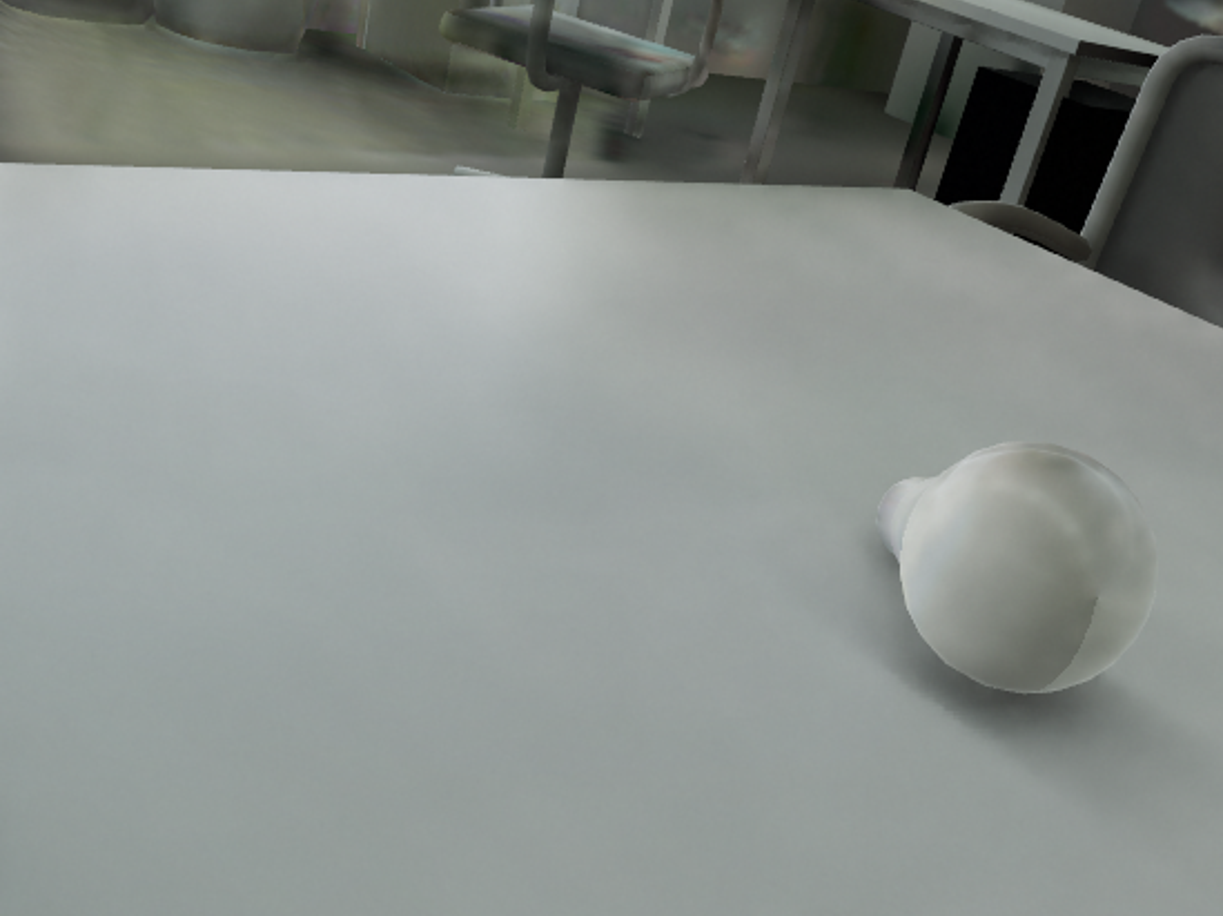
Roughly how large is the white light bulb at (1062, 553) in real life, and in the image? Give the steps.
Physical size ≈ 6.3 cm
Edge pixels: (909, 611), (1149, 521)
Size in pixels = sqrt((1149 - 909)^2 + (611 - 521)^2) = 256 px
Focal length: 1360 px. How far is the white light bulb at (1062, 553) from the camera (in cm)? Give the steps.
Distance from the camera = focal length * physical size / size in pixels = 1360 * 6.3 / 256 = 33.5 cm
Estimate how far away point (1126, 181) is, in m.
1.519
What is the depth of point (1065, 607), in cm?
32.5
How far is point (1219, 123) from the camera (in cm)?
147.8
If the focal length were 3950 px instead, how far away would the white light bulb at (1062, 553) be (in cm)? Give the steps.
Distance from the camera = focal length * physical size / size in pixels = 3950 * 6.3 / 256 = 97.2 cm
